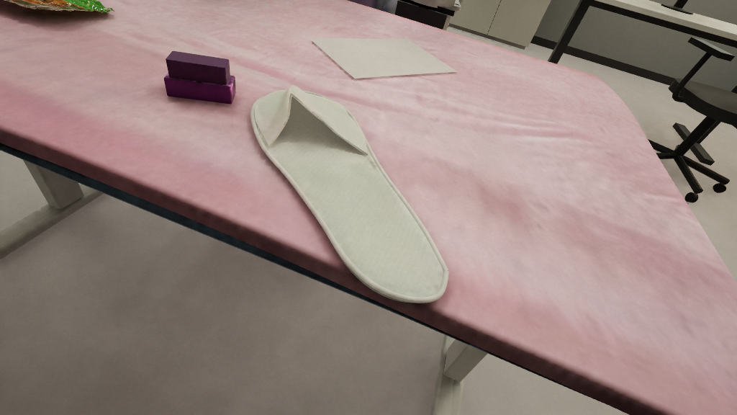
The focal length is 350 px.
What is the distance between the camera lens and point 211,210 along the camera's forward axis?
26.6 cm

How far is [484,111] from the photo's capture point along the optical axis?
0.505 meters

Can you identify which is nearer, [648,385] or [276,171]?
[648,385]

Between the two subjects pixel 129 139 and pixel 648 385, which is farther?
pixel 129 139

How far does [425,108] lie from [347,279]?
11.98 inches

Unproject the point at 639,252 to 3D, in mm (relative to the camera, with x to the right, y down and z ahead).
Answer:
(261, 43, 333)

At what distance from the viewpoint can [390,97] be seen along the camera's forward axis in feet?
1.562

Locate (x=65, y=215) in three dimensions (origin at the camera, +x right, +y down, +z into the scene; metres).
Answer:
(-0.945, 0.026, 1.080)

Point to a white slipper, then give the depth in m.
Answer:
[305,152], 0.334 m

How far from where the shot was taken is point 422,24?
79.1cm

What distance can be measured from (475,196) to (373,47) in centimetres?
38.3

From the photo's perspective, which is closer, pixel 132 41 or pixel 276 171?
pixel 276 171

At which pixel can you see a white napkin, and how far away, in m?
(371,63), 0.547 m

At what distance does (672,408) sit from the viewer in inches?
8.66

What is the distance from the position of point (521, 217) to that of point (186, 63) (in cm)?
36.9

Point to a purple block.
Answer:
[199, 78]

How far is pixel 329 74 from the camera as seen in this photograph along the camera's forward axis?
1.614 ft

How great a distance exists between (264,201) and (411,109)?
260 mm

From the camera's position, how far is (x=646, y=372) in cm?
23.6

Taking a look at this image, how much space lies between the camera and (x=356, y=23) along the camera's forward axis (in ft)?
2.294
